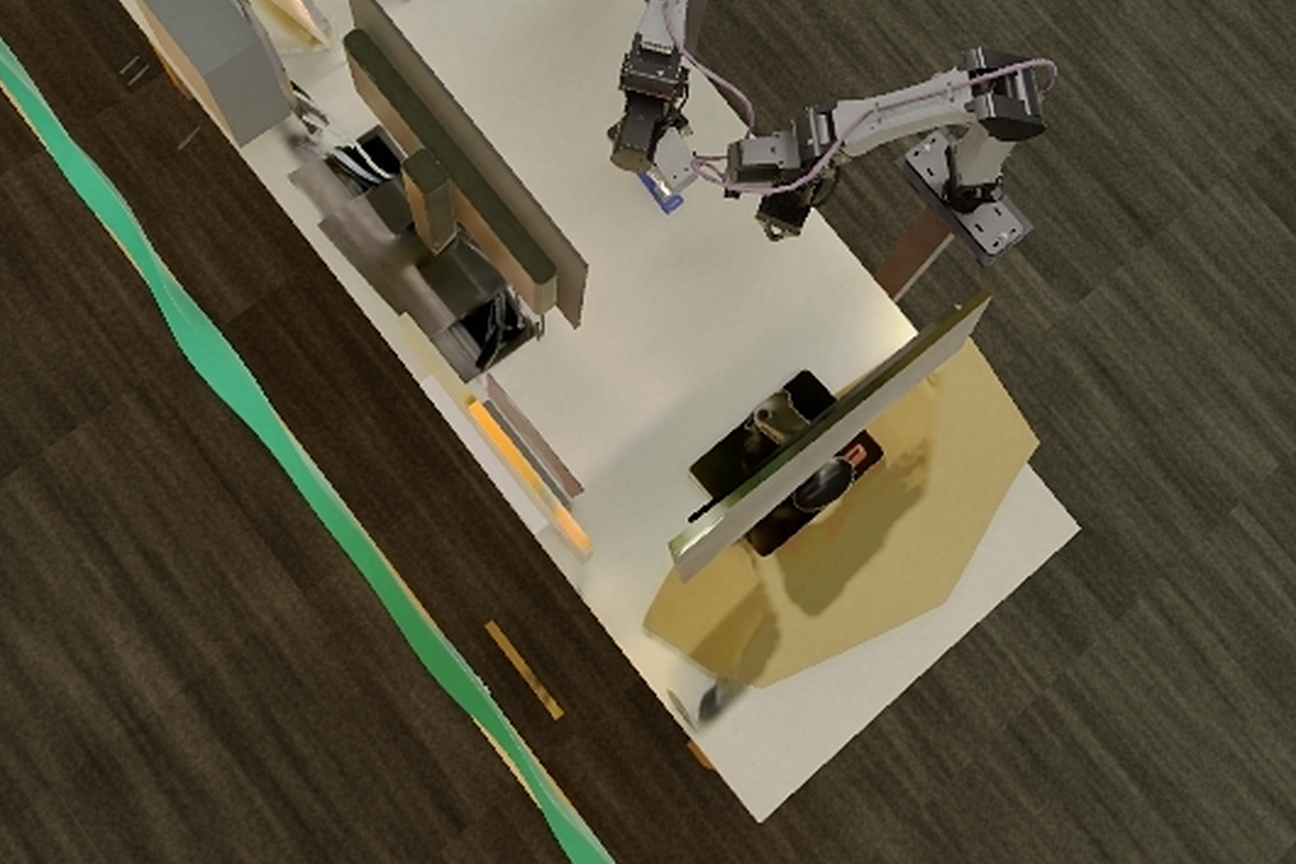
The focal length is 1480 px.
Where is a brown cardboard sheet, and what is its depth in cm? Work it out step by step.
Pixel: (882, 584)
Opposite edges: (703, 666), (1022, 419)
Size in pixels = √((1022 - 703)² + (666 - 419)²) = 403 px
Actual size ≈ 57.8 cm
Distance = focal length × actual size / size in pixels = 1480 × 57.8 / 403 = 212.3 cm
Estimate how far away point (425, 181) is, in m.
1.841
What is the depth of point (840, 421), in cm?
170.8
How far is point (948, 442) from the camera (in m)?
2.127
